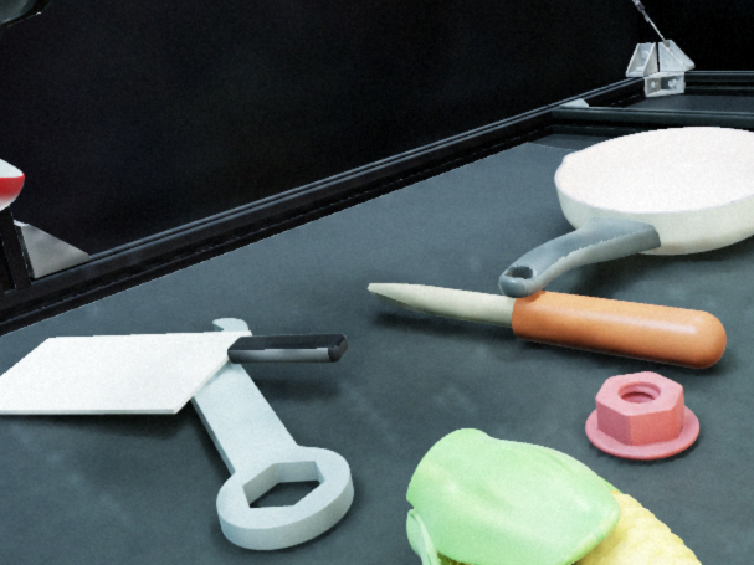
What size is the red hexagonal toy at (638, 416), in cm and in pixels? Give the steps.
Actual size ≈ 3.3 cm
Edge pixels: (586, 424), (690, 409)
Size in the image = √((690 − 586)² + (424 − 409)²) = 105 px
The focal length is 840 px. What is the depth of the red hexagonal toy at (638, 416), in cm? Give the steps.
Depth = focal length × actual size / size in the image = 840 × 3.3 / 105 = 26.4 cm
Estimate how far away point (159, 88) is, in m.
0.476
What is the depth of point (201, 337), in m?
0.340
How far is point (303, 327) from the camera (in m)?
0.372
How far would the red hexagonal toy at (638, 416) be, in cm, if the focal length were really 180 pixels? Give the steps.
Depth = focal length × actual size / size in the image = 180 × 3.3 / 105 = 5.7 cm
